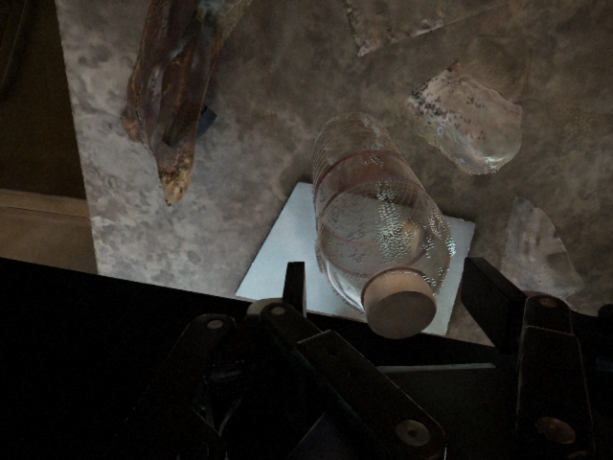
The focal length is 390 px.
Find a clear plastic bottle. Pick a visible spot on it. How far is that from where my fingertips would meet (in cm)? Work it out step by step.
Where the fingertips would meet: pixel (380, 274), depth ≈ 17.1 cm
Clear plastic bottle: pixel (397, 220), depth ≈ 16.3 cm
Forward = object depth - fingertip depth = 16.3 - 17.1 = -0.8 cm
Right of the fingertips ≈ 0.5 cm
Down from the fingertips ≈ -2.4 cm
Straight-line distance = √(forward² + right² + down²) = √((-0.8)² + 0.5² + (-2.4)²) = 2.6 cm
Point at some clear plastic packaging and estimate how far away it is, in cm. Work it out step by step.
Location: (491, 91)
Edges: (449, 65), (521, 145)
Size in the image = √((521 - 449)² + (145 - 65)²) = 108 px
Real size ≈ 7.6 cm
Depth = focal length × real size / size in the image = 390 × 7.6 / 108 = 27.4 cm
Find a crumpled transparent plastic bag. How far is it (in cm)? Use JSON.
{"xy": [192, 37], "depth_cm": 24.6}
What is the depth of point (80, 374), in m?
0.195
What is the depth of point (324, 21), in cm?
27.4
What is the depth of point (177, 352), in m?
0.101
